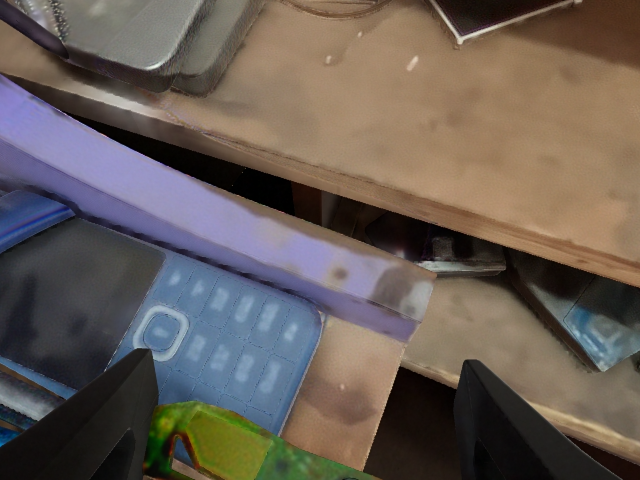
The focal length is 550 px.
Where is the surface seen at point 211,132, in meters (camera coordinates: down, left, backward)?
(-0.041, 0.041, -0.209)

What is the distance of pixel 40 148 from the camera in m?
0.155

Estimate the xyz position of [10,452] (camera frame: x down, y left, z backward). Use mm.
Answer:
(27, 39, -70)

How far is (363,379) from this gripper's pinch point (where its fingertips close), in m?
0.069

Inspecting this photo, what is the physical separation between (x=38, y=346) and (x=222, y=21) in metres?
0.135

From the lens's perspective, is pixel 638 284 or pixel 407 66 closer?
pixel 638 284

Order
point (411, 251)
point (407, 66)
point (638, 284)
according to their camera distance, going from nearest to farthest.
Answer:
point (638, 284), point (407, 66), point (411, 251)

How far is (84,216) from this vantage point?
7.39 inches

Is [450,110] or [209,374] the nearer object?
[209,374]

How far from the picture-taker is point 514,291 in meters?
0.267

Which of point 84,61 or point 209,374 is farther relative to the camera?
point 84,61

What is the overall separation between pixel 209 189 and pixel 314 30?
0.332 ft

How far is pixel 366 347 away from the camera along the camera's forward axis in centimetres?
17.9

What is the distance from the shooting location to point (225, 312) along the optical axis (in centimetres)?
16.9

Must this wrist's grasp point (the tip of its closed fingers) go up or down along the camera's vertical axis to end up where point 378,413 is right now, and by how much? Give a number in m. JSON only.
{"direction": "down", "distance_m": 0.026}

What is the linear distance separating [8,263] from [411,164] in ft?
0.454

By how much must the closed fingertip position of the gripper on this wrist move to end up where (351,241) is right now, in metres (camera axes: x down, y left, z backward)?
(-0.027, -0.012, -0.051)

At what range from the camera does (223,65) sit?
21.7cm

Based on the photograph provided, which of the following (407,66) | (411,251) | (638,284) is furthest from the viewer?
(411,251)

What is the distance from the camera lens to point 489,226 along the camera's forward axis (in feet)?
0.646

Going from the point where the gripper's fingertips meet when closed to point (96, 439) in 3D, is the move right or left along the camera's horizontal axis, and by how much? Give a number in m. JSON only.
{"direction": "left", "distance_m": 0.030}

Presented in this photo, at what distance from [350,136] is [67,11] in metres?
0.112

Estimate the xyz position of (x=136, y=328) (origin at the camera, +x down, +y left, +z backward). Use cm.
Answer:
(2.7, 5.5, -16.7)

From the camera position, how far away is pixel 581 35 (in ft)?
0.741

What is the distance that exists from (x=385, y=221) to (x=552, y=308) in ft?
0.282

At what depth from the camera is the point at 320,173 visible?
0.206 meters
